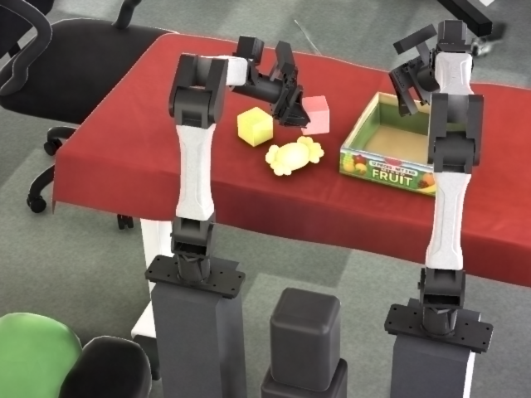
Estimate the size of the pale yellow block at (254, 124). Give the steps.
Real size ≈ 8.3 cm
Opposite edges: (248, 110), (262, 142)
Size in pixels = √((262 − 248)² + (142 − 110)²) = 35 px
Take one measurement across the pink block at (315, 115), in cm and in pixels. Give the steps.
Real size ≈ 8.3 cm
Opposite edges: (315, 97), (315, 134)
Size in pixels = 134 − 97 = 37 px
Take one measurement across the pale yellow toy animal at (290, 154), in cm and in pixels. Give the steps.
Real size ≈ 12.3 cm
Opposite edges: (270, 164), (317, 143)
Size in pixels = √((317 − 270)² + (164 − 143)²) = 51 px
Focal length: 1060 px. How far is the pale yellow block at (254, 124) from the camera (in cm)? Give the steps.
Distance from the camera = focal length × real size ÷ size in pixels = 1060 × 8.3 ÷ 35 = 251.4 cm
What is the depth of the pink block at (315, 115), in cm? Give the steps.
Distance from the camera = focal length × real size ÷ size in pixels = 1060 × 8.3 ÷ 37 = 237.8 cm
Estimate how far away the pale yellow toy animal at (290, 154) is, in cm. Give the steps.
Distance from the camera = focal length × real size ÷ size in pixels = 1060 × 12.3 ÷ 51 = 255.6 cm
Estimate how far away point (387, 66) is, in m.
4.246
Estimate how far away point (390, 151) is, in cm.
247.8
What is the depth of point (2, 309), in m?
3.199
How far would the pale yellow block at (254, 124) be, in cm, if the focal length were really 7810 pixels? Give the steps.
Distance from the camera = focal length × real size ÷ size in pixels = 7810 × 8.3 ÷ 35 = 1852.1 cm
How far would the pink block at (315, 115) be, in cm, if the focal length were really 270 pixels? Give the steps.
Distance from the camera = focal length × real size ÷ size in pixels = 270 × 8.3 ÷ 37 = 60.6 cm
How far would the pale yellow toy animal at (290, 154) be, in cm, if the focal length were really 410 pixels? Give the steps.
Distance from the camera = focal length × real size ÷ size in pixels = 410 × 12.3 ÷ 51 = 98.9 cm
